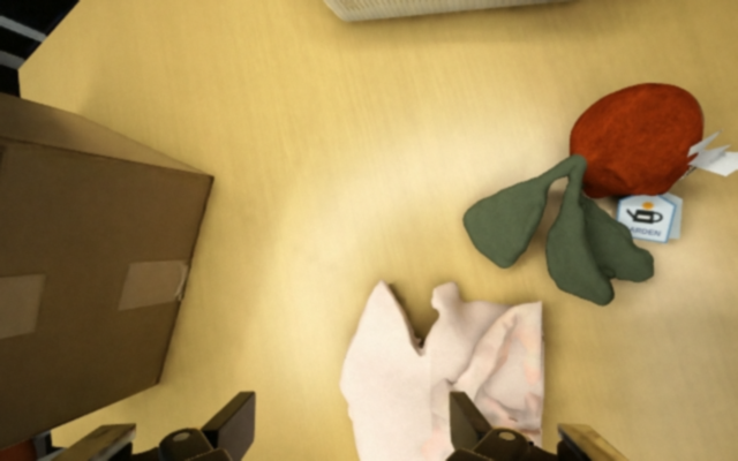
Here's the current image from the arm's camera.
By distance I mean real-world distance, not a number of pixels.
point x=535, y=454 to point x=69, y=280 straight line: 476 mm
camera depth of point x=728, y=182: 234 mm
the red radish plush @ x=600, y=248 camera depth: 253 mm
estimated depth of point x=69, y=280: 362 mm
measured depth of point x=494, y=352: 265 mm
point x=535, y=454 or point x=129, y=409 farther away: point x=129, y=409
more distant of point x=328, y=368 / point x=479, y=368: point x=328, y=368
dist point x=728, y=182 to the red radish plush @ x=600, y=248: 97 mm
